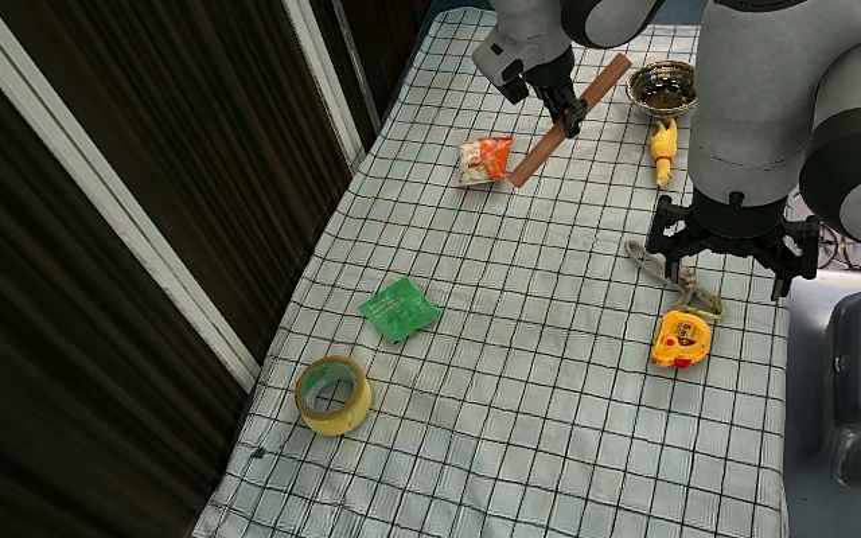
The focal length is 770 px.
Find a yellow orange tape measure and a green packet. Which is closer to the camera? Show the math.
Yellow orange tape measure: at (674, 349), depth ~ 101.1 cm
Green packet: at (400, 320), depth ~ 115.7 cm
Comparison: 101.1 < 115.7
Closer: yellow orange tape measure
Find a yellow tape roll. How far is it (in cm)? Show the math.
Pixel: (338, 421)
Edges: (316, 361), (350, 430)
Size in the image = sqrt((350 - 316)**2 + (430 - 361)**2) = 77 px
Real size ~ 10.9 cm
Depth = focal length * real size / size in the image = 770 * 10.9 / 77 = 109.0 cm
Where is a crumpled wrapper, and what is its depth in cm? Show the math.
Pixel: (474, 170)
Edges: (460, 162), (506, 159)
Size in the image = sqrt((506 - 460)**2 + (162 - 159)**2) = 46 px
Real size ~ 8.0 cm
Depth = focal length * real size / size in the image = 770 * 8.0 / 46 = 133.9 cm
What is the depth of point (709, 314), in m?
1.050
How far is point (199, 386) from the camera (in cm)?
109.7
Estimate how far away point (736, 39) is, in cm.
50.5
